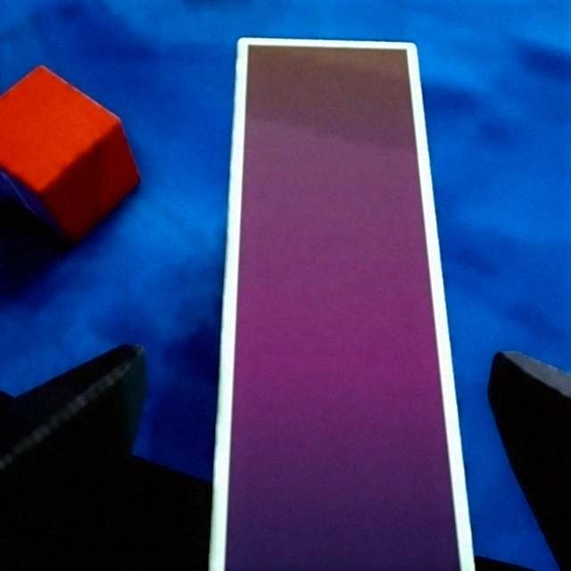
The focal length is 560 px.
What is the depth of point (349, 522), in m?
0.08
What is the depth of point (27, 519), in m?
0.07
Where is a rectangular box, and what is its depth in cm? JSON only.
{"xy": [355, 177], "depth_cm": 10.4}
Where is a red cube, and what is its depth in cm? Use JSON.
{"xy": [44, 118], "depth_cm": 14.8}
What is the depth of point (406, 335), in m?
0.09
